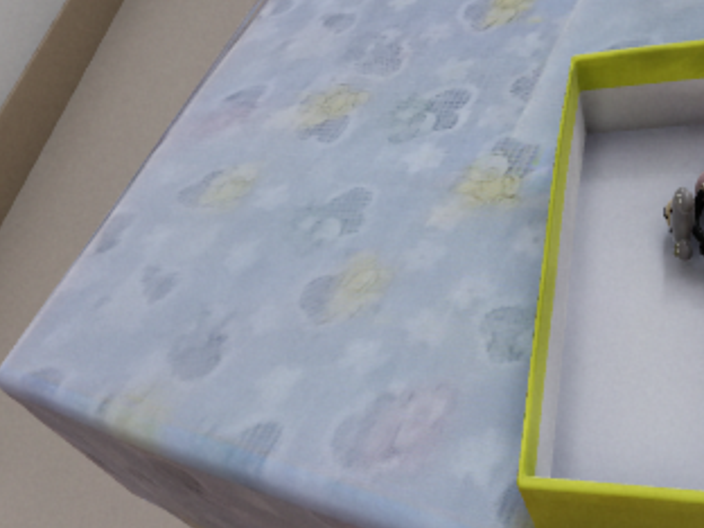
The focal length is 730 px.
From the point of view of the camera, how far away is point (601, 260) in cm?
23.5

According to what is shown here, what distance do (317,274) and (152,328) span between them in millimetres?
70

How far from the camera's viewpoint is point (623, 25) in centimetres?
30.0

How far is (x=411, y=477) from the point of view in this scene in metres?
0.216

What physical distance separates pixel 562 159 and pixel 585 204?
1.14 inches

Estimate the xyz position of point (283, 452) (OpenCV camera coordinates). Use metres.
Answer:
(-0.022, 0.062, 0.238)

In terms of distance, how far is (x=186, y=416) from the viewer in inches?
10.35

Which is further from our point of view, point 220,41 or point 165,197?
point 220,41

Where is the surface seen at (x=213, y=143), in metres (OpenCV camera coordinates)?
(-0.063, -0.055, 0.354)

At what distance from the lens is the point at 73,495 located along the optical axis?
903mm

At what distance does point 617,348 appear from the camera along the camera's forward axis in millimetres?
214

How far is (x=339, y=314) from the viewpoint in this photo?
0.264 m

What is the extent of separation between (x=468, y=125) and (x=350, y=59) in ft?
0.273

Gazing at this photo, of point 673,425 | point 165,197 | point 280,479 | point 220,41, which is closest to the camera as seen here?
point 673,425

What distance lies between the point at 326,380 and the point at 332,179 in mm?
96

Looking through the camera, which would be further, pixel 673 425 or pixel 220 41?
pixel 220 41

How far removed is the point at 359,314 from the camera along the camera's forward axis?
26.1cm
